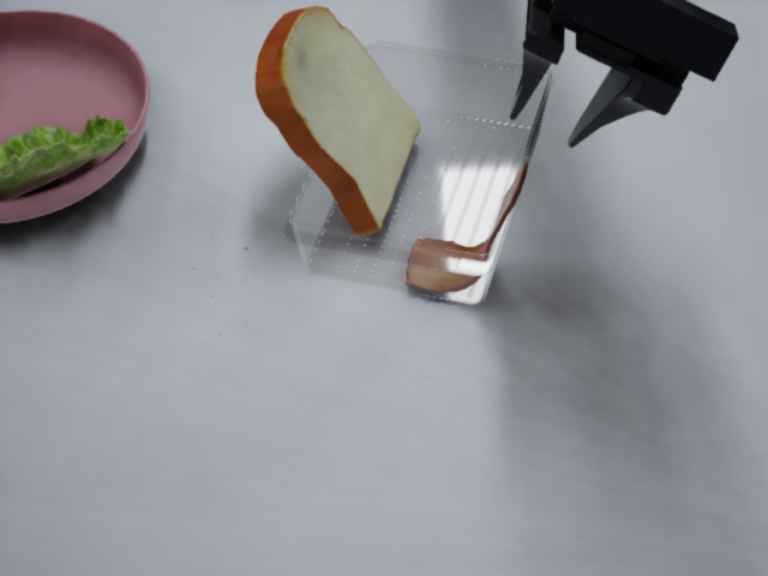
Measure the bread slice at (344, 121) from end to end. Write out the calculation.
True span: about 13.5 cm
Endpoints: (273, 27), (395, 188)
Span in the image = sqrt((395 - 273)^2 + (188 - 27)^2) = 202 px
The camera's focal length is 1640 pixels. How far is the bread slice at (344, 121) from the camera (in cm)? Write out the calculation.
Depth = focal length * true span / span in the image = 1640 * 13.5 / 202 = 109.6 cm
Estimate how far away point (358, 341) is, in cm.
102.4
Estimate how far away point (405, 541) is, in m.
0.921
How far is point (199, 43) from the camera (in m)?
1.232
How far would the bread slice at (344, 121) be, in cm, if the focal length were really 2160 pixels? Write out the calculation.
Depth = focal length * true span / span in the image = 2160 * 13.5 / 202 = 144.4 cm
